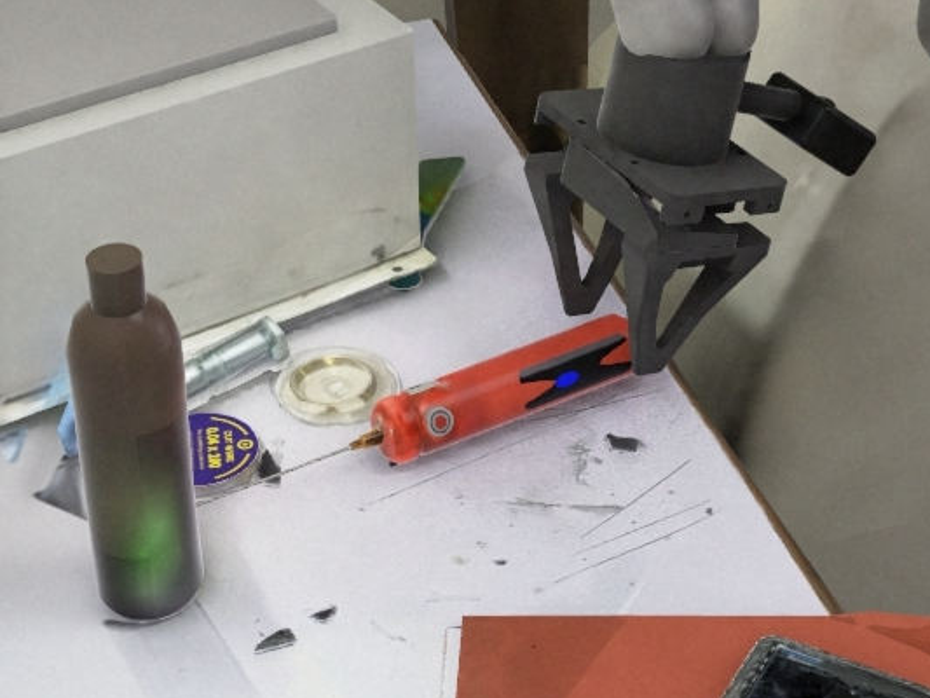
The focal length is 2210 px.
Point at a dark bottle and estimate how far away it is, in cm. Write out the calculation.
Location: (131, 533)
Opposite edges: (77, 438), (188, 424)
Apparent size = sqrt((188 - 77)^2 + (438 - 424)^2) = 112 px
Real size: about 4.1 cm
Distance = focal length * real size / apparent size = 2210 * 4.1 / 112 = 80.9 cm
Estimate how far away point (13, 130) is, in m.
0.906
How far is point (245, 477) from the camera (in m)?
0.920
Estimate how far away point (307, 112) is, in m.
0.970
